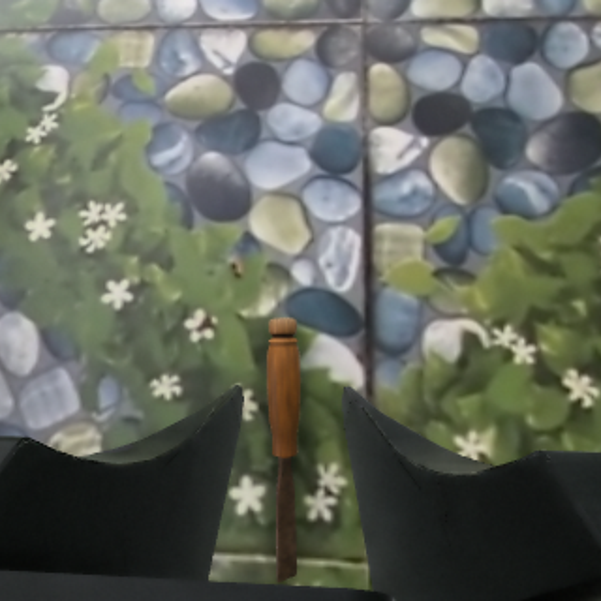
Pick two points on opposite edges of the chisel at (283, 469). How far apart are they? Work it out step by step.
Real size ≈ 15.4 cm
Edge pixels: (283, 317), (283, 580)
Size in the image = 580 - 317 = 263 px
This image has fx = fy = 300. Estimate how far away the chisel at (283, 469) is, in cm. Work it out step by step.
Depth = focal length · real size / size in the image = 300 · 15.4 / 263 = 17.6 cm
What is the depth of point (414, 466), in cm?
6.1
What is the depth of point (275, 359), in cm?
18.6
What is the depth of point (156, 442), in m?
0.078
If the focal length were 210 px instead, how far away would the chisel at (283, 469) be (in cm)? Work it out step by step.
Depth = focal length · real size / size in the image = 210 · 15.4 / 263 = 12.3 cm
